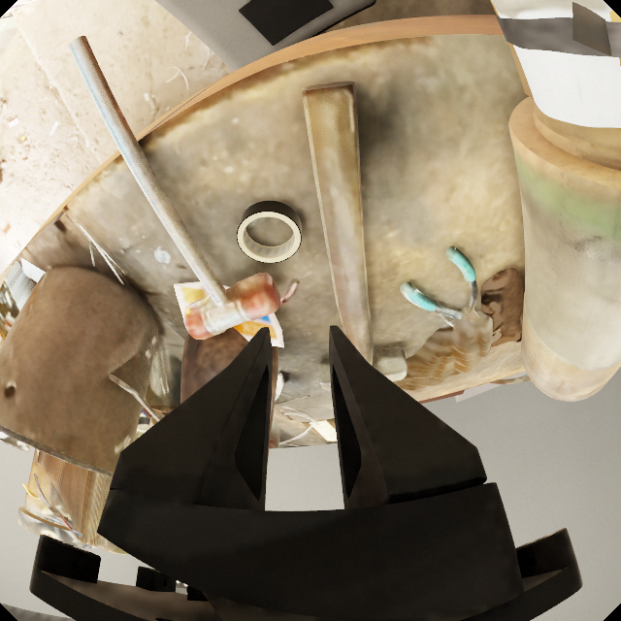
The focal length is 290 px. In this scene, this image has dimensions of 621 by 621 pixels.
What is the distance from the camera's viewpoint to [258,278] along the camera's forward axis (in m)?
0.225

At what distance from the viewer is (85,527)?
0.255 meters

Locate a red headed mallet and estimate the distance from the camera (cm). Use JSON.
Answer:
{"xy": [241, 298], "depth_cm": 22.3}

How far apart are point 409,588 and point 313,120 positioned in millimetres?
176

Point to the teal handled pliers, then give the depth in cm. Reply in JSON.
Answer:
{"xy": [451, 252], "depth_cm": 22.5}

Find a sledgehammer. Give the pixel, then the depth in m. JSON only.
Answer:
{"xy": [343, 253], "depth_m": 0.198}

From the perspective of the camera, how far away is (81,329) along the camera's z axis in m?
0.213

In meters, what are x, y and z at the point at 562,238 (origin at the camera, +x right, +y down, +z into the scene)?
(0.133, -0.038, 0.112)

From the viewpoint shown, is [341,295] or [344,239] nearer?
[344,239]

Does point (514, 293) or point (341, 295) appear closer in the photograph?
point (341, 295)

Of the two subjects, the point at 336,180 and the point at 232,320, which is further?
the point at 232,320

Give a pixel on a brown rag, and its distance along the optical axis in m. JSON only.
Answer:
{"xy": [434, 358], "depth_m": 0.342}

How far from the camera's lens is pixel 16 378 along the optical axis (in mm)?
151

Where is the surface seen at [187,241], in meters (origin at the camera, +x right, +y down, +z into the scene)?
(-0.087, -0.049, 0.193)

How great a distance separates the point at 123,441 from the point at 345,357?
25.9 centimetres

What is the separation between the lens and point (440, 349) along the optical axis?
0.328 m

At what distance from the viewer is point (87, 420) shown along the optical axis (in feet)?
0.606

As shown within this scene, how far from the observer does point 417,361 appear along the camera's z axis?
1.202ft

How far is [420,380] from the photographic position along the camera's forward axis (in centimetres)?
39.0

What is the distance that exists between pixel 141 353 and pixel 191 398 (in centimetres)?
26.7

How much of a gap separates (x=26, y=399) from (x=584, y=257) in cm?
38.3
